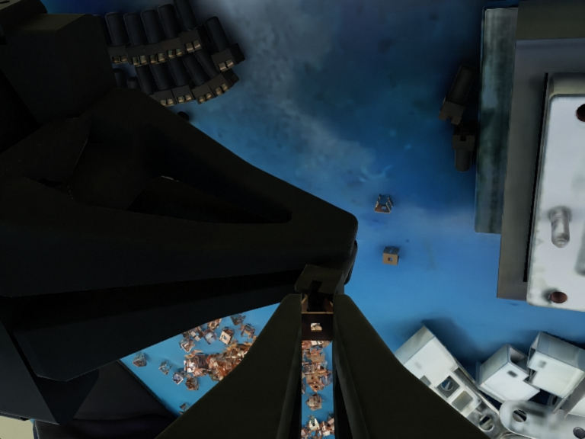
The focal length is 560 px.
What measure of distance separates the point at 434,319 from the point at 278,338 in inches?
9.09

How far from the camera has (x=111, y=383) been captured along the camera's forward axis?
0.438 meters

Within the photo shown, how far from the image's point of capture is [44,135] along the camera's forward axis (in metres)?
0.137

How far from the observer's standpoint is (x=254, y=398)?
6.9 cm

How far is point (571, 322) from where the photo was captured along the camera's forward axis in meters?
0.273

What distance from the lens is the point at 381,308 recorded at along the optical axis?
1.018ft

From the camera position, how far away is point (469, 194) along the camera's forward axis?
25.0cm

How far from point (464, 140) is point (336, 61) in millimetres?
62

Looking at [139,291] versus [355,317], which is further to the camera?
[139,291]

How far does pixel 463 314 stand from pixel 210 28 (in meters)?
0.188

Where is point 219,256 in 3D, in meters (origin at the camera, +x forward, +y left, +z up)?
(0.120, 0.016, -0.008)

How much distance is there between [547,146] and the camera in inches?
6.42

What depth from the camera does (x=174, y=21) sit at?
243 mm

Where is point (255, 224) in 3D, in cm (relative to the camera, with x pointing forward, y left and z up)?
(12.8, 0.8, -0.1)

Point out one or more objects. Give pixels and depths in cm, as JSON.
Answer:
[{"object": "black plunger", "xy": [196, 37], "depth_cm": 24.0}, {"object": "white housing", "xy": [555, 373], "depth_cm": 27.3}]

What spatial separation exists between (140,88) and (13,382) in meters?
0.165

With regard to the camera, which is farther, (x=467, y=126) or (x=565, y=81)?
(x=467, y=126)

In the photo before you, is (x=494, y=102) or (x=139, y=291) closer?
(x=139, y=291)
